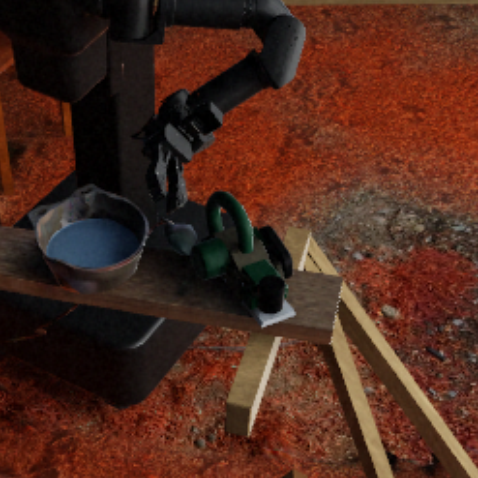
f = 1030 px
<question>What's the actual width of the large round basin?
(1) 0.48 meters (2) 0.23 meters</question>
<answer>(2)</answer>
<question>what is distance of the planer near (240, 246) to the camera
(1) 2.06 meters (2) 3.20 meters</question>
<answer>(1)</answer>
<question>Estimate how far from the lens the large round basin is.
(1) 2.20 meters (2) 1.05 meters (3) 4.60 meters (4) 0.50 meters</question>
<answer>(1)</answer>
